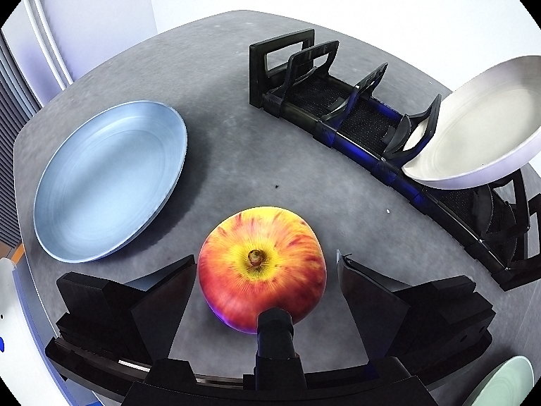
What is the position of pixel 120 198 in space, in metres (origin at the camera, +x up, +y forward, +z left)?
(0.004, 0.175, 0.140)

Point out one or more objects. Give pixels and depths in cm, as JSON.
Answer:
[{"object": "black plate rack", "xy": [365, 134], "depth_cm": 22.1}, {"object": "blue plate", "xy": [118, 176], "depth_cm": 18.6}]

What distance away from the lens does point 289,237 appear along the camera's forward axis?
4.03 inches

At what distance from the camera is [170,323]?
88 mm

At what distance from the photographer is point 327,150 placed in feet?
0.72

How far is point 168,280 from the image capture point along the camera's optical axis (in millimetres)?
92

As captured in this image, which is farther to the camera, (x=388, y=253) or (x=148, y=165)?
(x=148, y=165)

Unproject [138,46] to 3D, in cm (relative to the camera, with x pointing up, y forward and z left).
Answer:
(38.9, 38.2, 32.7)

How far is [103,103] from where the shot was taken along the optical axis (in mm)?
258

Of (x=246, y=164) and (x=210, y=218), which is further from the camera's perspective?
(x=246, y=164)

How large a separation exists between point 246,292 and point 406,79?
47.5 centimetres

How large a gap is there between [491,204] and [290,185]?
23.8 cm

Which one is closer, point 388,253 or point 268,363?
point 268,363

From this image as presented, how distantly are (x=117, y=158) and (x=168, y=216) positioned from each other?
0.334 ft

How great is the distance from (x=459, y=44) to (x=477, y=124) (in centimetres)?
37.5

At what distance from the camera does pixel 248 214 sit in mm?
112

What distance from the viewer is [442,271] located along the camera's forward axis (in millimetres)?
159

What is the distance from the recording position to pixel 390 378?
0.094ft
